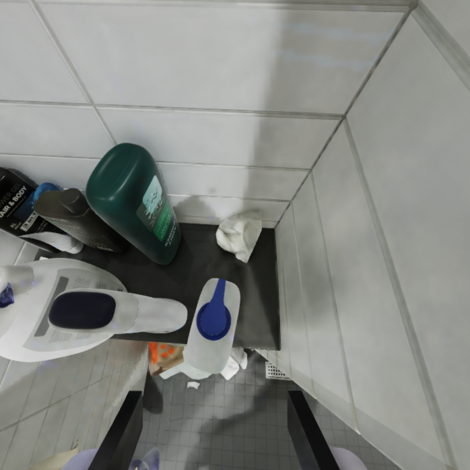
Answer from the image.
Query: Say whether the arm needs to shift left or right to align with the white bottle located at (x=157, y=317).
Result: That's left.
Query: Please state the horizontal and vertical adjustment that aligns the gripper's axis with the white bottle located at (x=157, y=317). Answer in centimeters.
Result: It's 5.3 cm left and 1.1 cm up in the gripper's frame.
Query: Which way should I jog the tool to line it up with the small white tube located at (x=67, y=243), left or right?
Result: Left, judging by the image.
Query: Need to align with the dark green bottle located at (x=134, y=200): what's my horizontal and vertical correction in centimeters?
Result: I'd say 7.9 cm left and 11.6 cm up.
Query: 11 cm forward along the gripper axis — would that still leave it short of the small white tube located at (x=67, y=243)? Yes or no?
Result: Yes.
